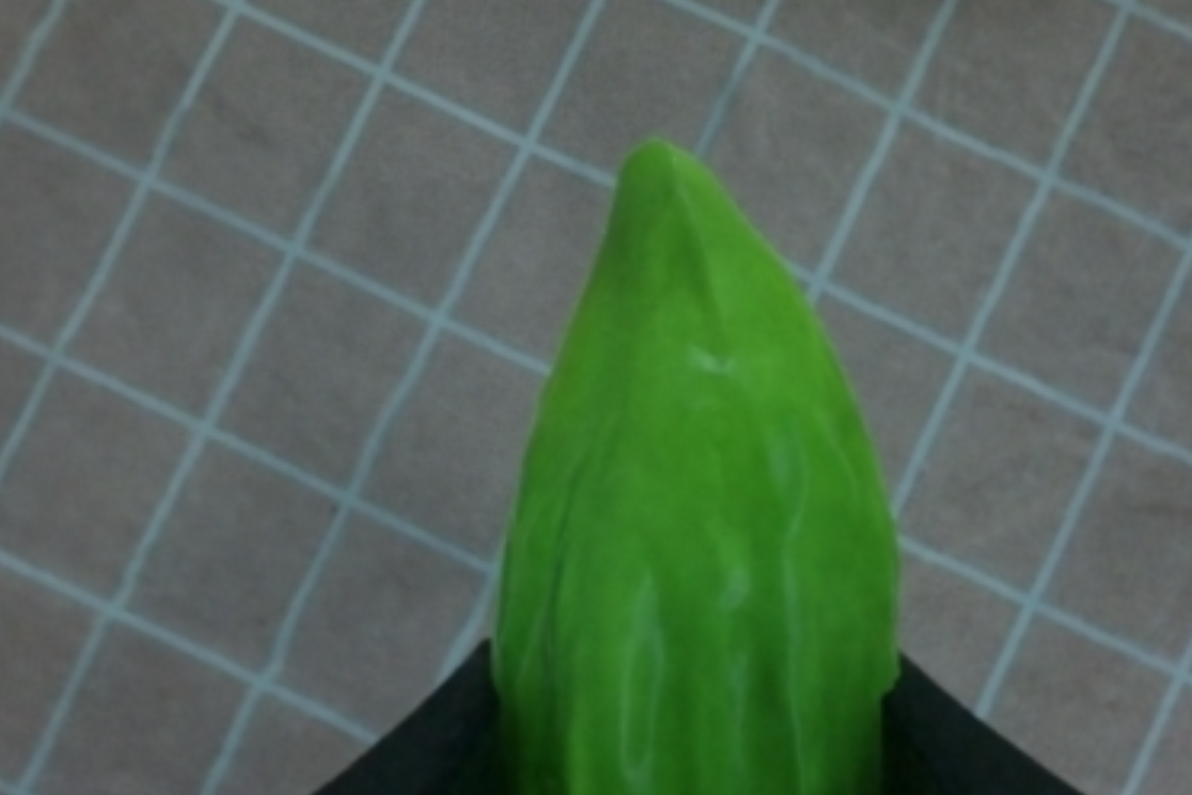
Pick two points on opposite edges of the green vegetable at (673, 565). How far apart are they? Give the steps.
Actual size ~ 4.3 cm
Endpoints: (499, 565), (899, 565)
Apparent size = 899 - 499 = 400 px
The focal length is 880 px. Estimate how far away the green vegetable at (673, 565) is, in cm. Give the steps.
Depth = focal length * actual size / apparent size = 880 * 4.3 / 400 = 9.5 cm
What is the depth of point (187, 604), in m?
0.21
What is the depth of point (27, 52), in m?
0.21
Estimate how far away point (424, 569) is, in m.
0.20
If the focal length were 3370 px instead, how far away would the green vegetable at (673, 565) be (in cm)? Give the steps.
Depth = focal length * actual size / apparent size = 3370 * 4.3 / 400 = 36.2 cm
